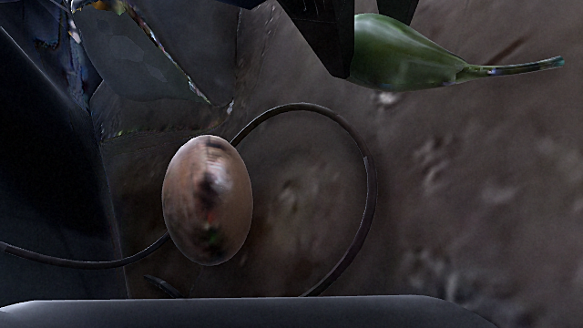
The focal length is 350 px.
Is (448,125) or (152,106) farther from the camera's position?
(152,106)

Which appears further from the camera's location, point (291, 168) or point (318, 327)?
point (291, 168)

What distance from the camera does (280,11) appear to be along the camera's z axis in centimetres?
29.2

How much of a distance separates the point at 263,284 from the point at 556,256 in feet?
0.47

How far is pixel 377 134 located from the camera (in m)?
0.20

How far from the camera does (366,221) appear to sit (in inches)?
6.95

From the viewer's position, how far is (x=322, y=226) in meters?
0.20

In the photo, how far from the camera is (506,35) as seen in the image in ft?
0.56

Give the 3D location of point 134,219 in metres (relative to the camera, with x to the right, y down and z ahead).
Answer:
(-0.134, 0.047, 0.299)

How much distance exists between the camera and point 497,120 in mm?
163

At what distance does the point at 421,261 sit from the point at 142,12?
26.6cm

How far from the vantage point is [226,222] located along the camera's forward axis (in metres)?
0.18

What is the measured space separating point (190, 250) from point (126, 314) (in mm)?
132

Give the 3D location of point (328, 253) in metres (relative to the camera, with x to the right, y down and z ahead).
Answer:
(0.020, 0.050, 0.193)

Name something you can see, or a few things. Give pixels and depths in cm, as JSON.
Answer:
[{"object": "potato", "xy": [208, 168], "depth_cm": 18.7}, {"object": "green eggplant", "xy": [392, 60], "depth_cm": 14.4}]

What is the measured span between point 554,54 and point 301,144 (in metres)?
0.14

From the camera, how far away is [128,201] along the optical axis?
31.3 centimetres

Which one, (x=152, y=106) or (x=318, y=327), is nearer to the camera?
(x=318, y=327)
